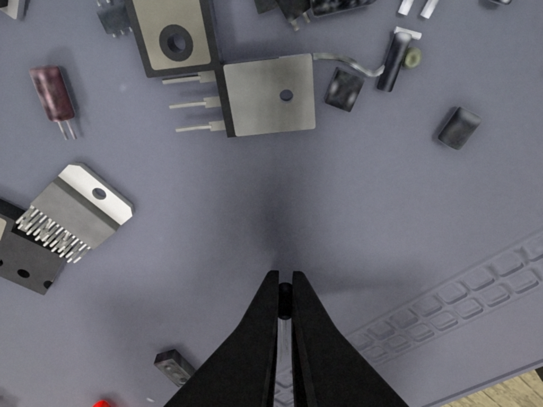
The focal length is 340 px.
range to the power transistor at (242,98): 7.3 cm.
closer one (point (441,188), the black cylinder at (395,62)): The black cylinder at (395,62).
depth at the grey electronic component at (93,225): 9.3 cm.
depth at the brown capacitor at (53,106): 7.5 cm.
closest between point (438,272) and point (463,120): Point (463,120).
